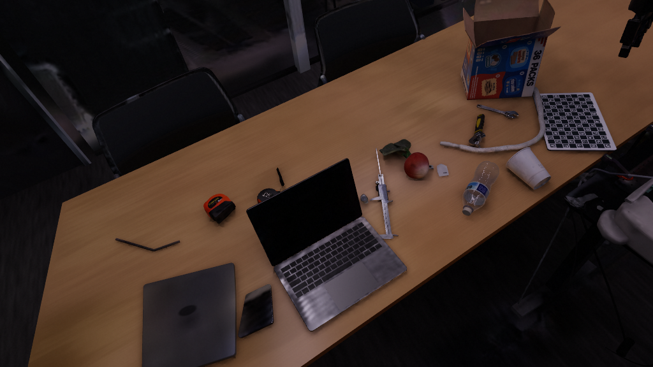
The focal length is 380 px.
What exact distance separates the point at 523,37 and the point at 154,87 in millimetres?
1312

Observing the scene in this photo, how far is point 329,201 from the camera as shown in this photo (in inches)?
41.86

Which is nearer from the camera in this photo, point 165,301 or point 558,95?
point 165,301

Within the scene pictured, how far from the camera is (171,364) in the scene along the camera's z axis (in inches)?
36.26

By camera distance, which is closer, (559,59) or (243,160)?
(243,160)

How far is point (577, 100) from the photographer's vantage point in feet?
4.527

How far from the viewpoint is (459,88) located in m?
1.515

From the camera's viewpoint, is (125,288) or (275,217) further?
(125,288)

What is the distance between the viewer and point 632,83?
4.714 ft

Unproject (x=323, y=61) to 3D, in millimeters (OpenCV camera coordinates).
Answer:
(-12, -523, 1630)

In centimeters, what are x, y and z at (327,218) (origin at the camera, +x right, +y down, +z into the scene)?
(0.3, 10.1, 108.7)

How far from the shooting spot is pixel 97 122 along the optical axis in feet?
4.460

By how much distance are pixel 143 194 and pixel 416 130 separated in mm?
986

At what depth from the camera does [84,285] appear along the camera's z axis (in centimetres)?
110.1

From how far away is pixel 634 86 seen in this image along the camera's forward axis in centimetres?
142.4

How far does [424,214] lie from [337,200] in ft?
0.907

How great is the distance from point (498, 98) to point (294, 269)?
1008 mm
